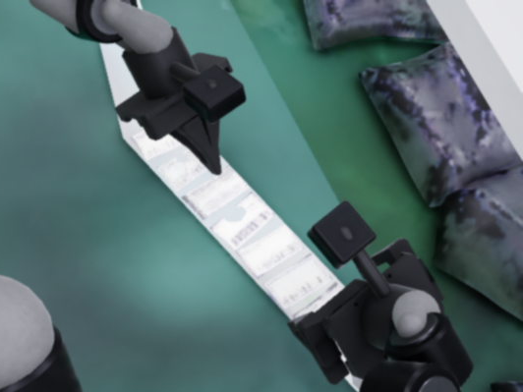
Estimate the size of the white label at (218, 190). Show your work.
True size ~ 5.8 cm
Endpoints: (192, 208), (239, 176)
Size in the image = sqrt((239 - 192)**2 + (208 - 176)**2) = 57 px
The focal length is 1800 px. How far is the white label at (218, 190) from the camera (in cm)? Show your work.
Depth = focal length * true size / size in the image = 1800 * 5.8 / 57 = 183.2 cm
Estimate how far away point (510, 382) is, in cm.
163.6
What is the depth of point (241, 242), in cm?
171.3
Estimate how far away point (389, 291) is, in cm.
151.4
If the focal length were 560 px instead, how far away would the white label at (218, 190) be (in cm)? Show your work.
Depth = focal length * true size / size in the image = 560 * 5.8 / 57 = 57.0 cm
